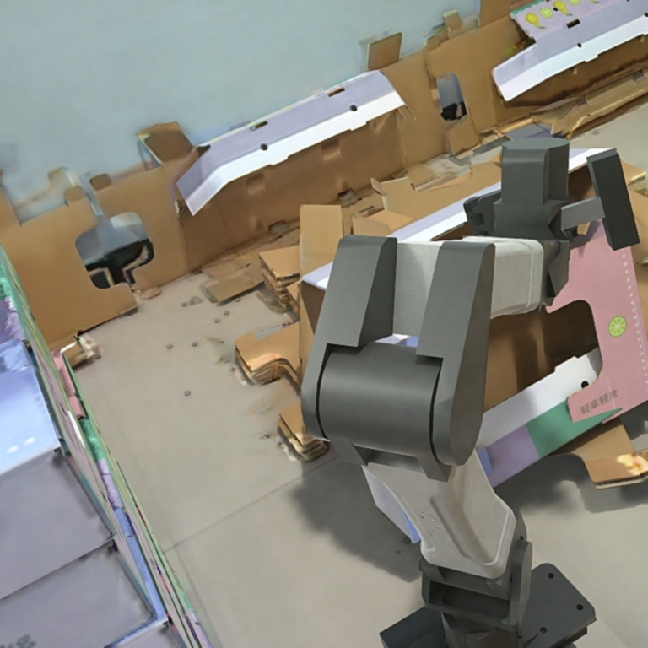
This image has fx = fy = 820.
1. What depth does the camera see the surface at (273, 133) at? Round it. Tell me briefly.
5 feet.
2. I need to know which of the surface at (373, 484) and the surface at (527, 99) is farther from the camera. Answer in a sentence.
The surface at (527, 99) is the more distant one.
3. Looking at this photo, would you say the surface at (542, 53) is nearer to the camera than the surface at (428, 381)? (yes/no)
no
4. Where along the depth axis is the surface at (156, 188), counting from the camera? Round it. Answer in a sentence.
I'd say 5 feet.
